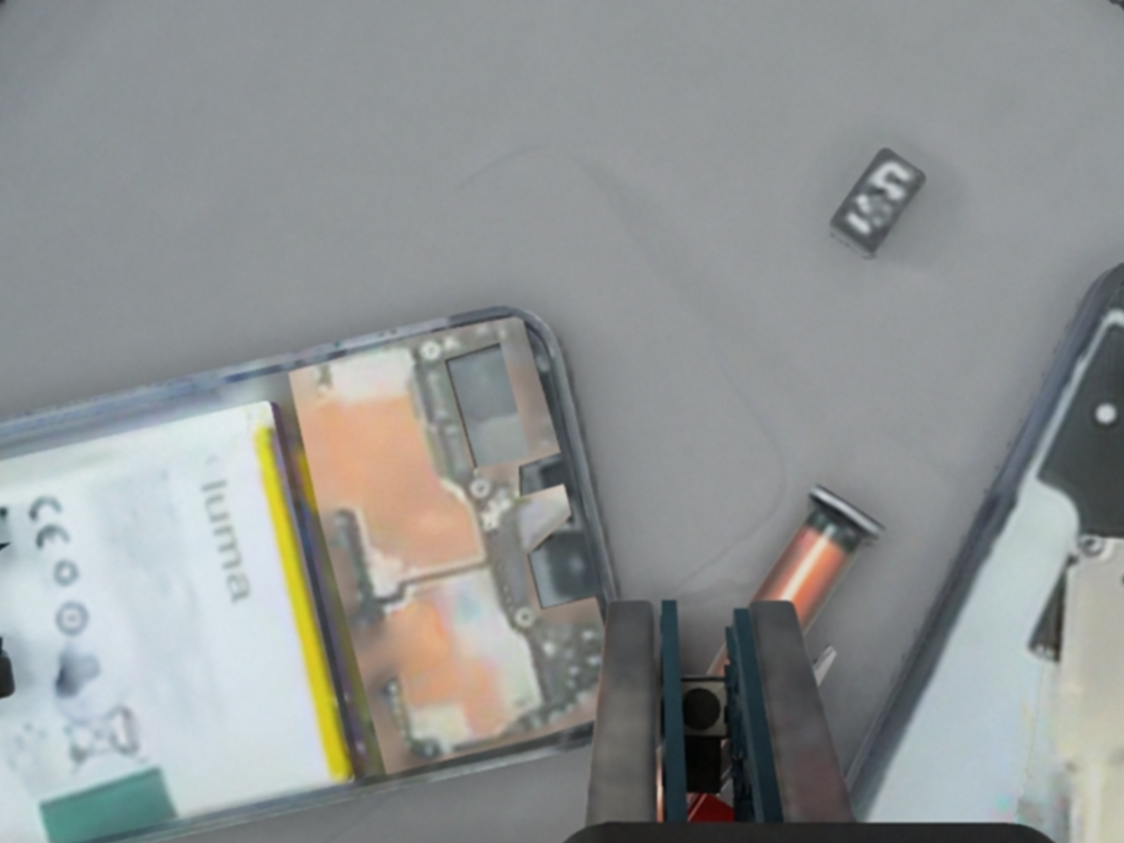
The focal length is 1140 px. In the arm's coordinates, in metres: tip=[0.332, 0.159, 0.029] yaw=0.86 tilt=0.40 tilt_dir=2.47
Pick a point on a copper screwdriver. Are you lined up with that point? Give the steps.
Copper screwdriver: pixel (799, 561)
Spot straight below the gripper: (692, 624)
Error right in the image ≈ 0.016 m
Error up in the image ≈ 0.012 m
Image right, in the arm's axes = (cos(yaw), sin(yaw)) = (cos(0.86), sin(0.86)) = (0.652, 0.758)
Image up, in the arm's axes = (-sin(yaw), cos(yaw)) = (-0.758, 0.652)
Move = error right × image right + error up × image up = 0.016 × (0.652, 0.758) + 0.012 × (-0.758, 0.652) = (0.001, 0.020) m
New position = tip + move = (0.332, 0.159) + (0.001, 0.020) = (0.333, 0.179) m
Distance to move = √(0.001² + 0.020²) = 0.02002 m
Lined up (within 0.02 m)? 0.02002 ≥ 0.02, so no
